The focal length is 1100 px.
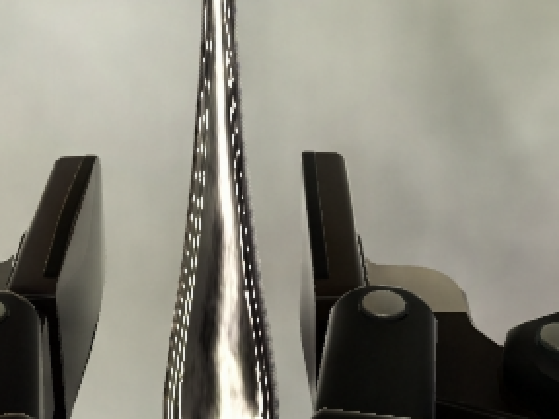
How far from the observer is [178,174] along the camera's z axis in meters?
0.291

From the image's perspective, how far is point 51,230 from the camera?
141mm

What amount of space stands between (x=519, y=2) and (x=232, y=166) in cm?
10.9

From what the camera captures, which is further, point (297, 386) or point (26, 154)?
point (297, 386)

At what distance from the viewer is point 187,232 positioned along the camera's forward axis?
0.636 feet

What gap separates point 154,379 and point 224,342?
0.137 meters

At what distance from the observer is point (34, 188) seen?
29.2 cm

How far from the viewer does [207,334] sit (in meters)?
0.195

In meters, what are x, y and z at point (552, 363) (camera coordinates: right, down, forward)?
(0.028, 0.016, 0.116)

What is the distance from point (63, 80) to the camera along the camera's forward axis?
0.906 feet

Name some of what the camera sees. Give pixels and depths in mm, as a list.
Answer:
- metal serving utensil (224,375): 195 mm

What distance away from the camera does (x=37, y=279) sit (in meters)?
0.131

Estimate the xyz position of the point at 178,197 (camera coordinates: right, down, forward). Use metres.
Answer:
(-0.027, -0.003, 0.294)

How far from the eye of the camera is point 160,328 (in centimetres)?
31.7

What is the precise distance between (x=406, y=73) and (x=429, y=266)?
0.059 m

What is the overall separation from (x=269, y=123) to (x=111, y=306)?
0.073m
